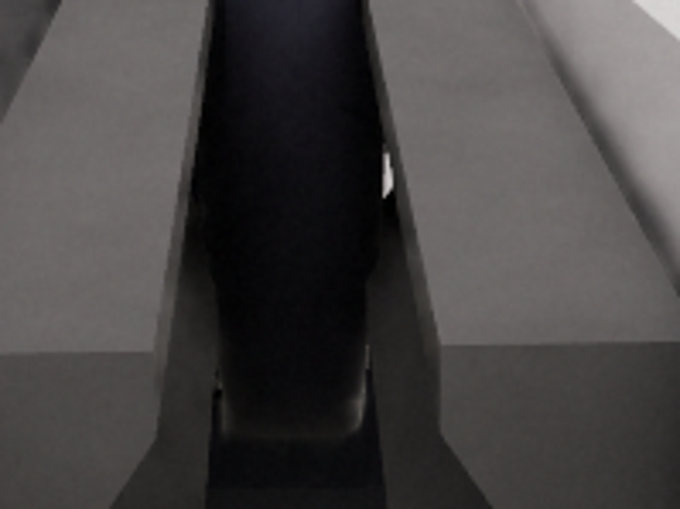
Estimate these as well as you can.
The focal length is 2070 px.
Relative to the camera, the spot at (425, 288) sits at a depth of 6.5 centimetres.
The 3D distance between the spot at (227, 435) and the spot at (425, 288) comes to 5.8 centimetres.
From where the picture was taken, the spot at (490, 281) is about 6.4 centimetres away.
Of the spot at (227, 435) and the spot at (179, 442), the one nearer the lens is the spot at (179, 442).
The spot at (268, 503) is at a depth of 12.5 centimetres.
